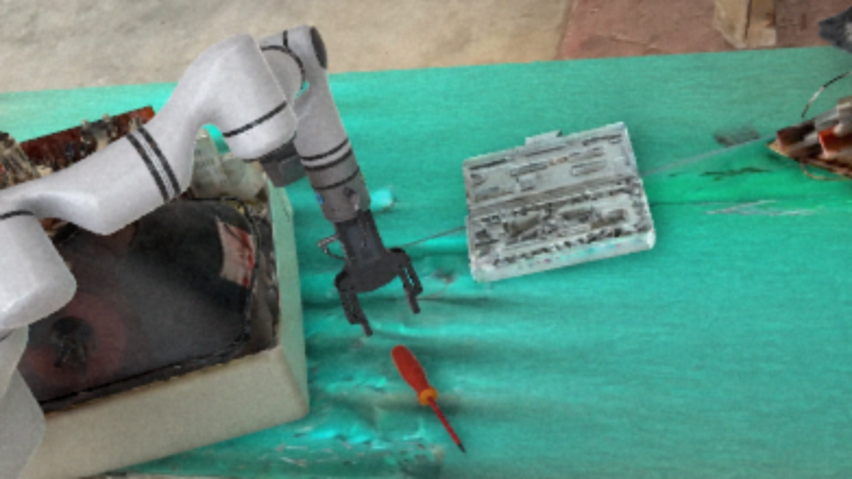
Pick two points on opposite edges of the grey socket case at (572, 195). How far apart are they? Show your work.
True size ≈ 23.7 cm
Endpoints: (466, 217), (642, 181)
Size in the image = √((642 − 466)² + (217 − 181)²) = 180 px
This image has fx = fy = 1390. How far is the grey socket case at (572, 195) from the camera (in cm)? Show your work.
Distance = focal length × true size / size in the image = 1390 × 23.7 / 180 = 183.0 cm
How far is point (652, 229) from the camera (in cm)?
175.3
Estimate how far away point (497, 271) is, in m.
1.790
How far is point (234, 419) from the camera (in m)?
1.692
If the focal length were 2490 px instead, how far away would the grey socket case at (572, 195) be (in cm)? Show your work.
Distance = focal length × true size / size in the image = 2490 × 23.7 / 180 = 327.9 cm
